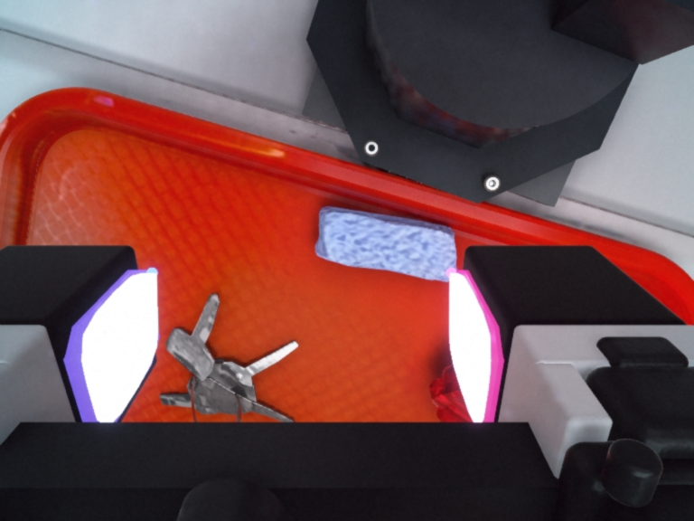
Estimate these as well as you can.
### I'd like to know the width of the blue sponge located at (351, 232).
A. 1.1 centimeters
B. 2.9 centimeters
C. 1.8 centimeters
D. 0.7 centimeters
B

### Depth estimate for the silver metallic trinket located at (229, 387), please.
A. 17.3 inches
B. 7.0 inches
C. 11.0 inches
C

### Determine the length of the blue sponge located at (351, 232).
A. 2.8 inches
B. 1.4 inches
A

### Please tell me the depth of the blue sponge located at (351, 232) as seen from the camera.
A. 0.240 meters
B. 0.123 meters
A

